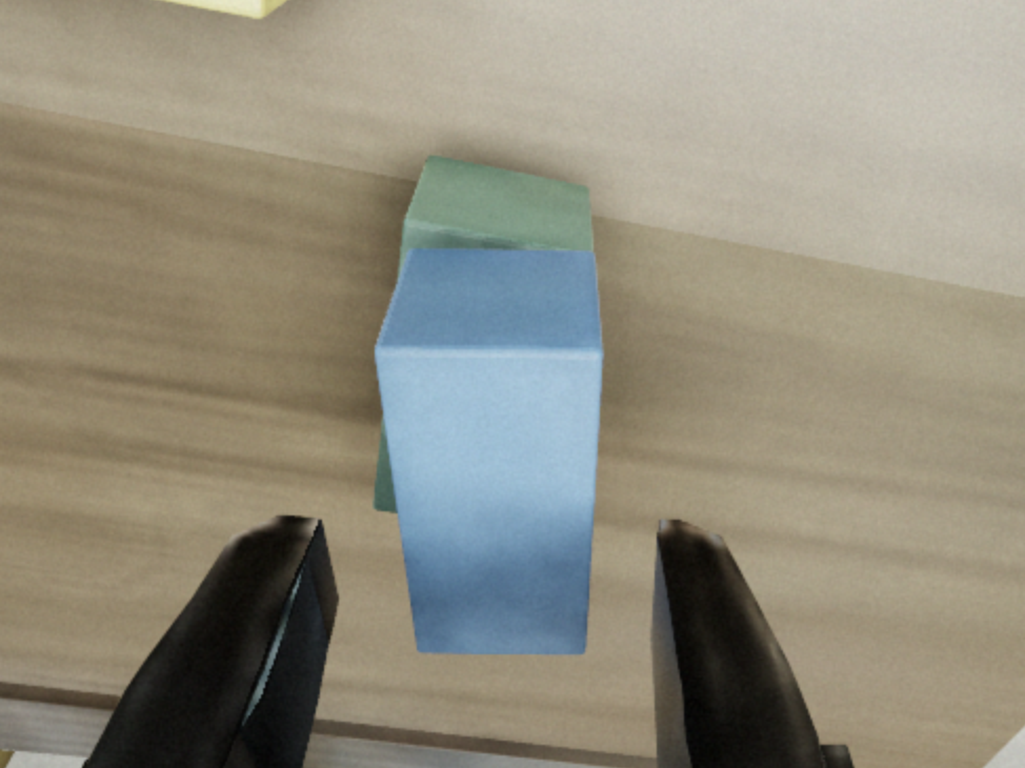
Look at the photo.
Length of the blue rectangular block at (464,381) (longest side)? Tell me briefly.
around 6.5 centimetres

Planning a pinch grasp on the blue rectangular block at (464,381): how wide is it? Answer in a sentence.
That'd be about 2.8 centimetres.

